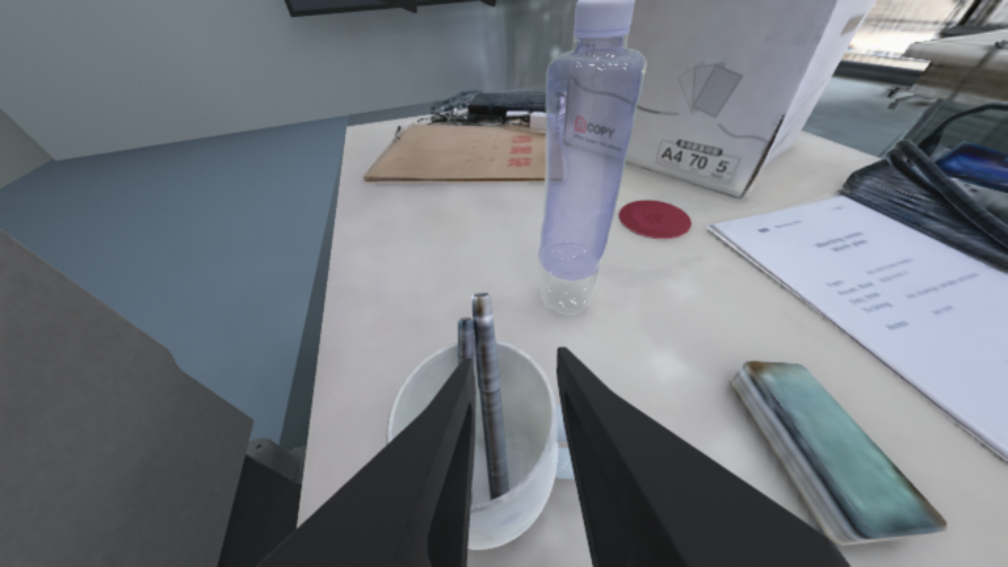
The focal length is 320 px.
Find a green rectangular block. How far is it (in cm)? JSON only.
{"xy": [827, 474], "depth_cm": 18.5}
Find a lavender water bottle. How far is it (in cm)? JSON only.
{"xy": [608, 74], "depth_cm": 17.3}
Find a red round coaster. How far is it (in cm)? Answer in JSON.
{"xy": [652, 225], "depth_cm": 41.6}
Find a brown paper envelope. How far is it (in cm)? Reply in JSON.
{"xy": [432, 148], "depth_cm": 63.0}
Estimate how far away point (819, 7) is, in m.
0.31
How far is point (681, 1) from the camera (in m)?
0.37
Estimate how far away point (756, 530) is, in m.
0.04
